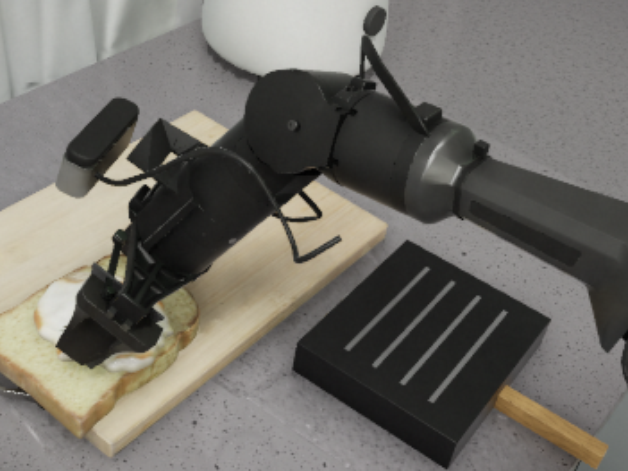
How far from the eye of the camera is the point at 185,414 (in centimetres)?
67.4

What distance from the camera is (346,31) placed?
96.5 centimetres

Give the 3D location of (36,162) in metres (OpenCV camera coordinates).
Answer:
(-0.249, -0.066, 0.863)

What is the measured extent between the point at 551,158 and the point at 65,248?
502 millimetres

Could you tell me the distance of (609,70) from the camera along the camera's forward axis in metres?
1.138

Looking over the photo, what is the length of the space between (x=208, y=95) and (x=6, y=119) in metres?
0.200

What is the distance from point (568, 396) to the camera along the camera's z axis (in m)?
0.733

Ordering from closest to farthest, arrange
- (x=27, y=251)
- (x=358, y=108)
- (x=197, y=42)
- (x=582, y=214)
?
(x=582, y=214) → (x=358, y=108) → (x=27, y=251) → (x=197, y=42)

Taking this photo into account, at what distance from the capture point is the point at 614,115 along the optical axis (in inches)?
41.74

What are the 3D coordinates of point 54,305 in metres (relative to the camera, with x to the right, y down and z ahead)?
(-0.184, 0.049, 0.683)

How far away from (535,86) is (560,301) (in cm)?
35.7

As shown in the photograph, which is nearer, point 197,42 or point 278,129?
point 278,129

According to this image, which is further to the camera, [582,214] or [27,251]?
[27,251]

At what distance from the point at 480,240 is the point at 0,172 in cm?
43.1

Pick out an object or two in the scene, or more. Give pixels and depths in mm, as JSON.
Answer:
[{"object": "bread slice", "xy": [11, 330], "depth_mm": 667}]

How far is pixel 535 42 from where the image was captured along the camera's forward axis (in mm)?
1168

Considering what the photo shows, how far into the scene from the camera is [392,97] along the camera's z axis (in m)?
0.500

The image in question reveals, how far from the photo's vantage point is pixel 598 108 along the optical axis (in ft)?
3.502
